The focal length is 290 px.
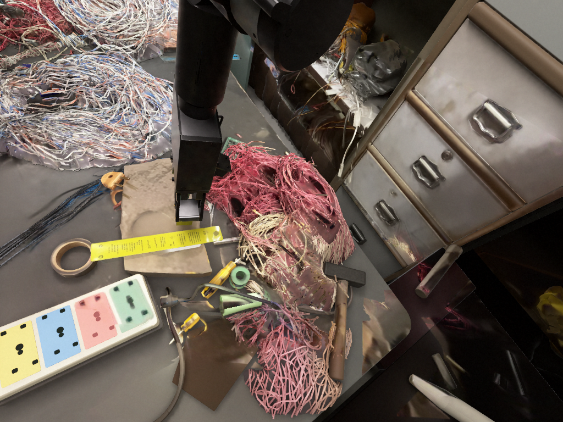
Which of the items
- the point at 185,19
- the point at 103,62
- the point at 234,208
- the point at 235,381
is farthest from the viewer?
the point at 103,62

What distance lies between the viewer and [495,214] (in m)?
0.632

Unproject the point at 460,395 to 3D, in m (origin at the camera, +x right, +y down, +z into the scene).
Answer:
(0.352, 0.364, 0.566)

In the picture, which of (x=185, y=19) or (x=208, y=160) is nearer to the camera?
(x=185, y=19)

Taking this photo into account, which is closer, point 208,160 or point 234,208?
point 208,160

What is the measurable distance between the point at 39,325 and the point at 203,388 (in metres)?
0.239

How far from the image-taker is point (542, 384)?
0.621m

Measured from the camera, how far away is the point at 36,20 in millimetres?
670

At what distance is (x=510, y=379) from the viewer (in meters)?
0.608

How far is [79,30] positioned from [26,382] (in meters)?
0.779

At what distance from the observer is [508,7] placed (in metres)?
0.493

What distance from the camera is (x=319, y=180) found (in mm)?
550

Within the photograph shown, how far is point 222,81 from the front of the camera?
0.838 ft

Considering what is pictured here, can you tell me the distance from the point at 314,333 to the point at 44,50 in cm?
84.6

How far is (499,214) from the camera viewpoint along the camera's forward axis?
0.624 metres

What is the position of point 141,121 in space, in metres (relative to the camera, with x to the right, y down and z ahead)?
(-0.294, -0.188, 0.604)

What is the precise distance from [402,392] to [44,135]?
81.2 cm
